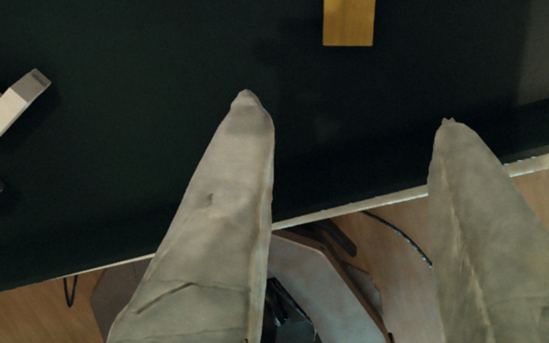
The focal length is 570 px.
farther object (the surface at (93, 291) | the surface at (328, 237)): the surface at (328, 237)
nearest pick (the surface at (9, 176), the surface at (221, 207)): the surface at (221, 207)
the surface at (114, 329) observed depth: 67 mm
